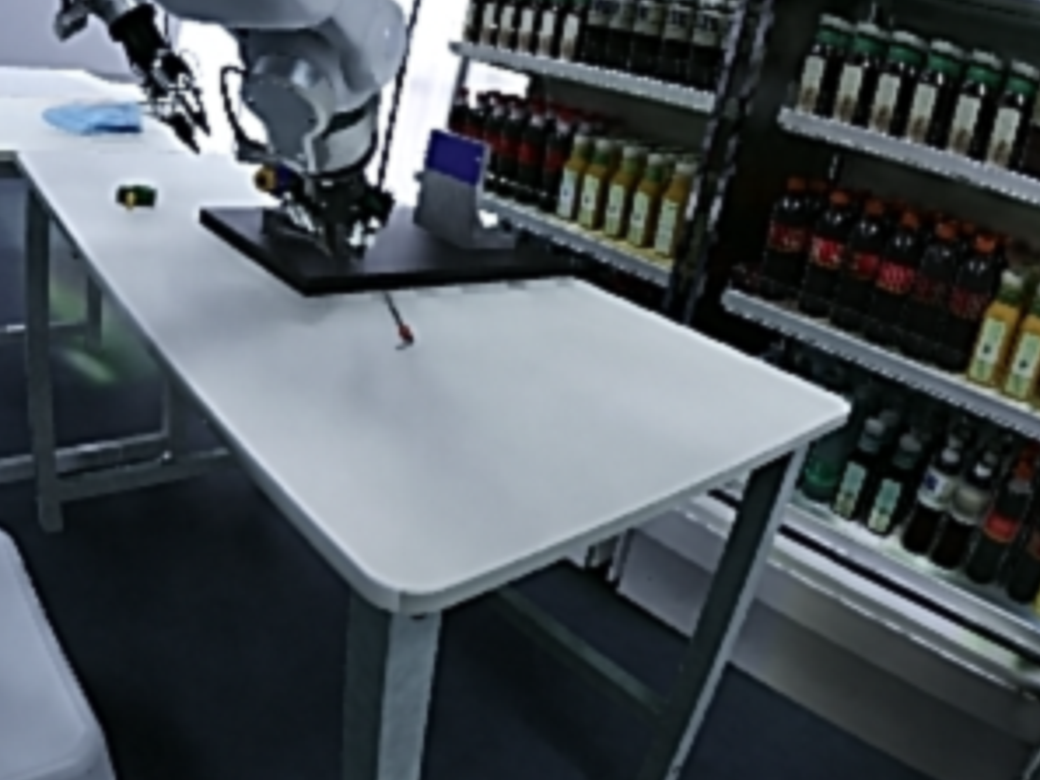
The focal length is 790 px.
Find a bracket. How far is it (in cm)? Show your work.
Position in the image: (453, 155)
Edges: (463, 136), (463, 247)
Size in the image = 247 − 136 = 111 px
True size ≈ 14.0 cm
Distance from the camera = focal length × true size ÷ size in the image = 790 × 14.0 ÷ 111 = 99.6 cm
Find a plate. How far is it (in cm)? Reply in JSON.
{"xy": [428, 264], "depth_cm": 86.2}
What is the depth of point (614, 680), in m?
0.999
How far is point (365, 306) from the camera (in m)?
0.748
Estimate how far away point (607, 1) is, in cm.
162.8
